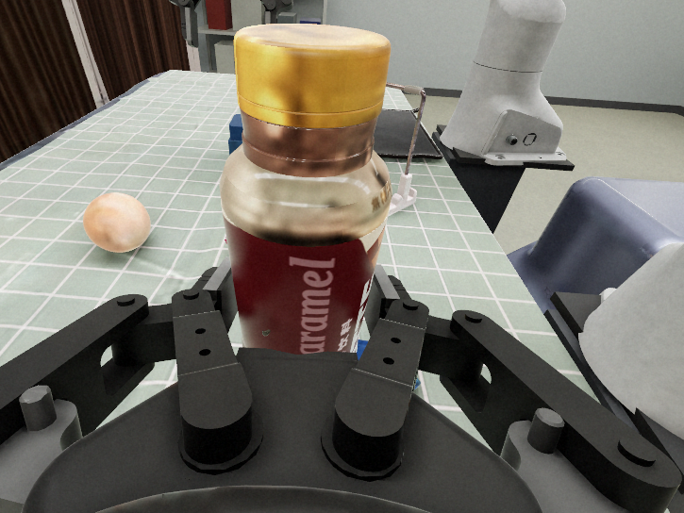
Q: From this vantage point, how far off is the ball at (120, 215)?
A) 153 millimetres B) 312 millimetres C) 75 millimetres
A: B)
Q: From this vantage point, how far off is the point at (330, 502)?
A) 27 millimetres B) 47 millimetres
A: A)
Q: From this vantage point, how far off is the wire stand at (396, 205)?
A) 459 millimetres B) 244 millimetres
A: A)
Q: From this vantage point, how far off is the point at (584, 269)?
A) 533 millimetres B) 934 millimetres
A: A)
Q: From this vantage point, how far off is the point at (444, 500)?
A) 56 millimetres B) 241 millimetres C) 116 millimetres D) 501 millimetres
A: A)
Q: From this vantage point, how far off is the bottle at (325, 217)?
A) 140 millimetres B) 88 millimetres
A: B)
